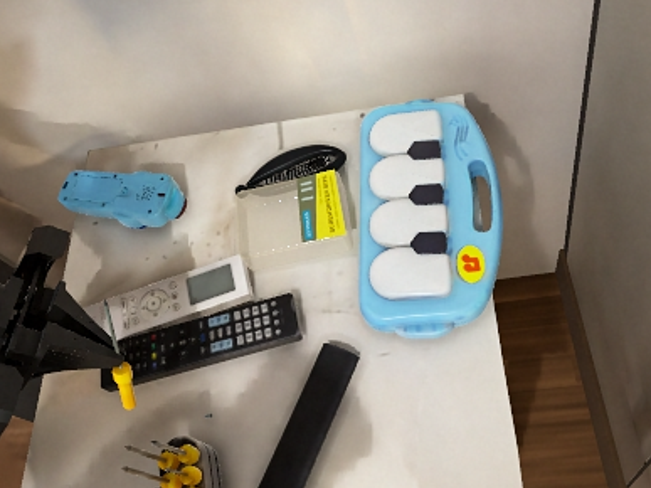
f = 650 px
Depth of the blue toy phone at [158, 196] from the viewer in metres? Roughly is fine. about 0.75 metres
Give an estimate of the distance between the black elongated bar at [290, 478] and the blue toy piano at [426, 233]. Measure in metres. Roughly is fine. about 0.26 metres
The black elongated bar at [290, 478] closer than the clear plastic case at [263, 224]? yep
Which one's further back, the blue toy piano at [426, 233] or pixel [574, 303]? pixel [574, 303]
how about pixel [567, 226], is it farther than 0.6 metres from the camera yep
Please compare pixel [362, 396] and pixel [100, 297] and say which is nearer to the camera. pixel [362, 396]
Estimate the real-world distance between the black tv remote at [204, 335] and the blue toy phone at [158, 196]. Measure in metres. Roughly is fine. about 0.19 metres
